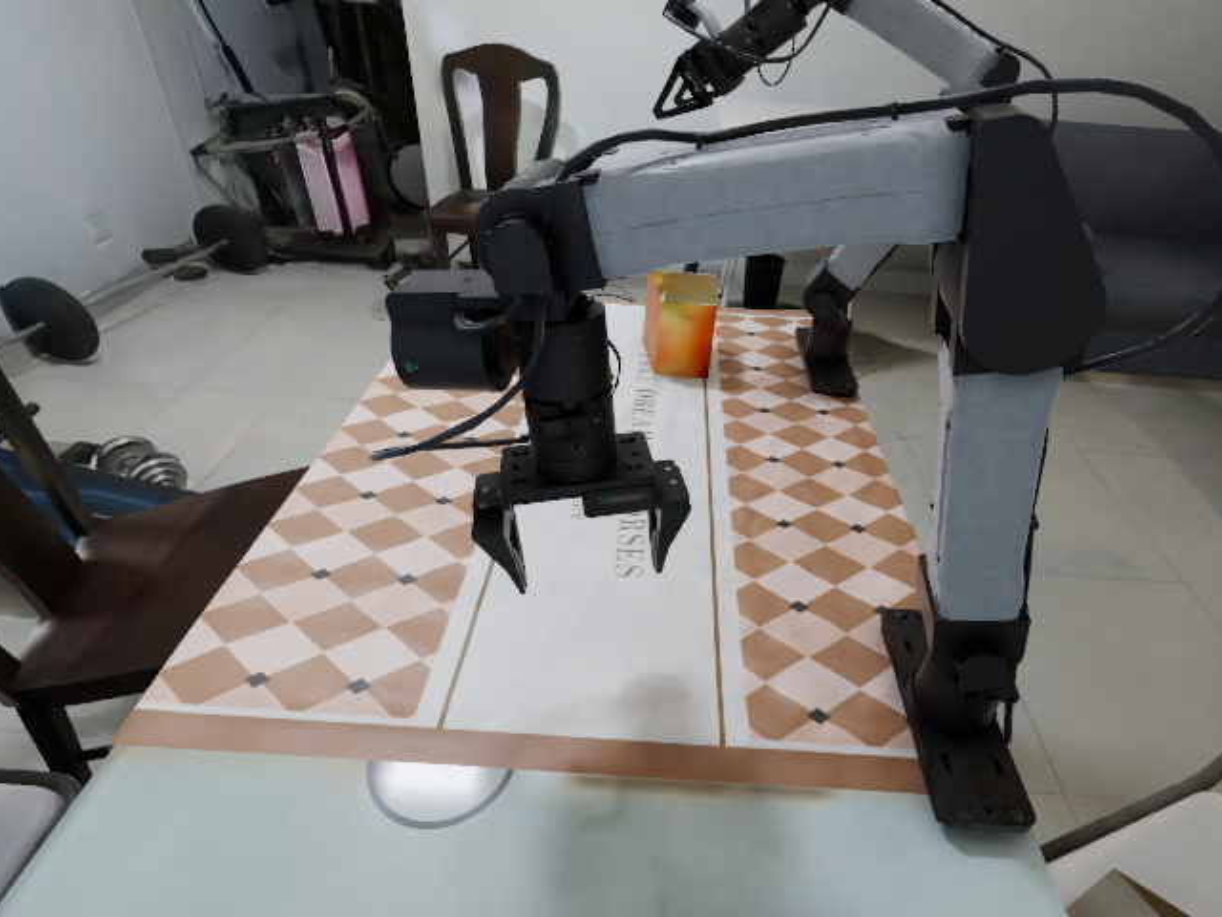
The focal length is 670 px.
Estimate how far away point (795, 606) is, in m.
0.667
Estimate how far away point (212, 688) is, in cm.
55.3
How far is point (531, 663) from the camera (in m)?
0.592
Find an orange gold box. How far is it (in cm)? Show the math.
Pixel: (684, 321)
Edge pixels: (674, 375), (684, 273)
Size in the image = √((684 − 674)² + (375 − 273)²) = 102 px
Real size ≈ 15.9 cm
Distance from the camera = focal length × real size / size in the image = 670 × 15.9 / 102 = 104.4 cm
